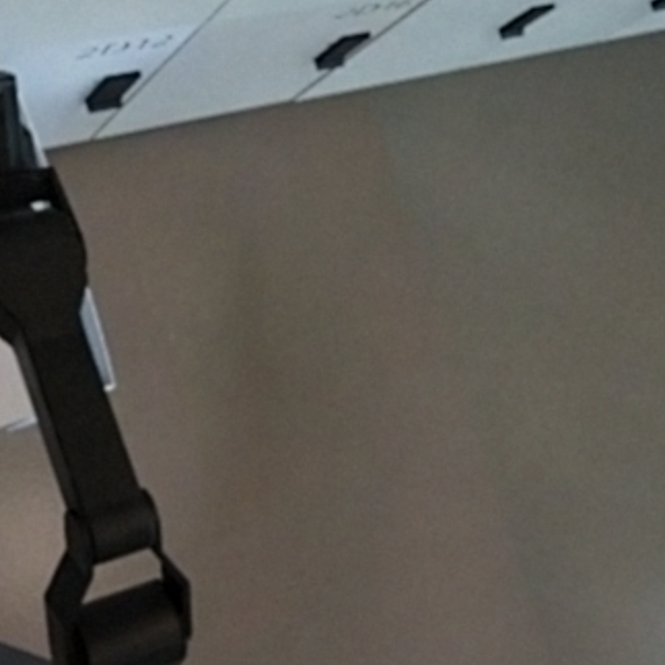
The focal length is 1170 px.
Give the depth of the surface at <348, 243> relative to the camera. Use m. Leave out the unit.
2.15
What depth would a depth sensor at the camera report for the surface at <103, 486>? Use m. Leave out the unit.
0.71
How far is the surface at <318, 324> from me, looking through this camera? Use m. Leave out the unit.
2.10
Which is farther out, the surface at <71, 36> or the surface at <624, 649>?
surface at <624, 649>
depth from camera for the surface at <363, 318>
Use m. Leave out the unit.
2.15
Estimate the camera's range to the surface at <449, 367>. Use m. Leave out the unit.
2.22
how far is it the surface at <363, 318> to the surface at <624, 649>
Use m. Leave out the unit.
0.86
